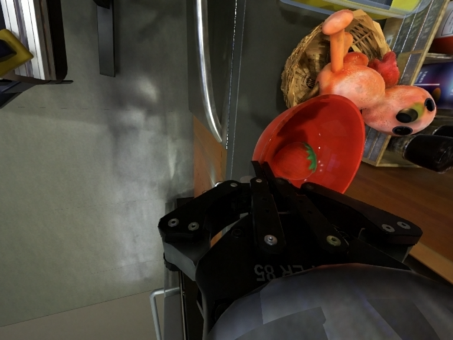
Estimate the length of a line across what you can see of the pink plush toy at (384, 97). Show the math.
True span ≈ 17.9 cm
Edges: (330, 48), (420, 130)
Span in pixels = √((420 - 330)² + (130 - 48)²) = 122 px
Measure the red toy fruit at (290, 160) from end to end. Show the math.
True span ≈ 4.4 cm
Edges: (273, 160), (316, 160)
Span in pixels = 316 - 273 = 43 px
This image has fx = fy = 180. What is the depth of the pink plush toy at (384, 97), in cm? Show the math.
Distance from the camera = focal length · true span / span in pixels = 180 · 17.9 / 122 = 26.4 cm
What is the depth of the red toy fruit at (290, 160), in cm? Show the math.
Distance from the camera = focal length · true span / span in pixels = 180 · 4.4 / 43 = 18.4 cm
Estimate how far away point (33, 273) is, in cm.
124.9
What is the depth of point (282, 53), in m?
0.307
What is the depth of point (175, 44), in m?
0.956
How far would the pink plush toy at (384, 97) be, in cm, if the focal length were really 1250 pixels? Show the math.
Distance from the camera = focal length · true span / span in pixels = 1250 · 17.9 / 122 = 183.4 cm
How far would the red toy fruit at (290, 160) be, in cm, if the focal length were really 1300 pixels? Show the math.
Distance from the camera = focal length · true span / span in pixels = 1300 · 4.4 / 43 = 133.0 cm
